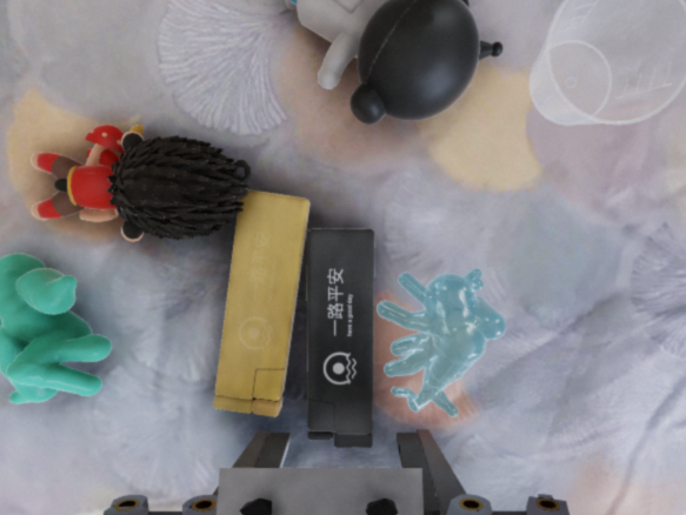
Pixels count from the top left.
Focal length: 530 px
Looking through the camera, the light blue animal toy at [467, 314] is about 0.173 metres away.
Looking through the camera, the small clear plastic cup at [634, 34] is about 0.173 metres away.
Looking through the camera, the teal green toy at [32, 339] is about 0.183 metres away.
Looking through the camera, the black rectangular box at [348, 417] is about 0.189 metres away.
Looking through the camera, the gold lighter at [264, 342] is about 0.188 metres away.
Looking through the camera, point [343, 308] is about 0.187 metres away.
